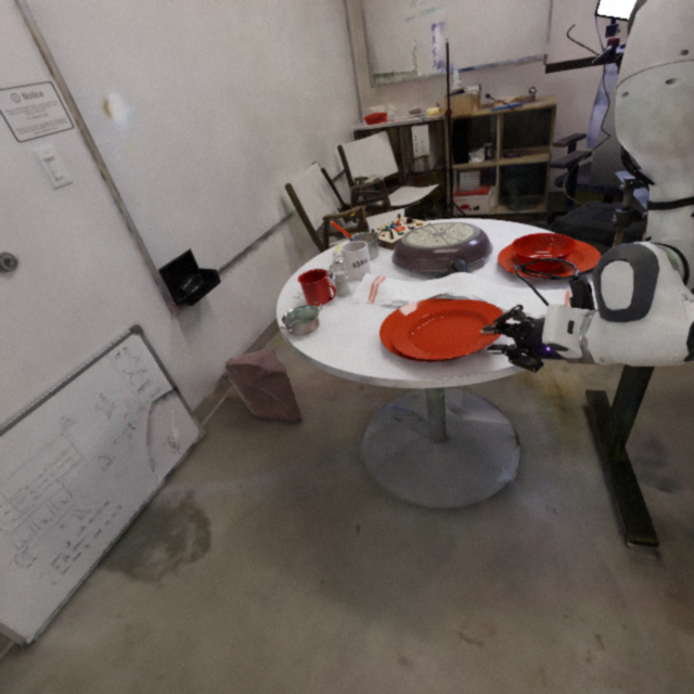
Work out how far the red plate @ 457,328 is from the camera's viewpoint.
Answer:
roughly 0.96 m
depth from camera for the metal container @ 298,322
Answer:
roughly 1.14 m
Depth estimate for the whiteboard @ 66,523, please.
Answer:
roughly 1.36 m
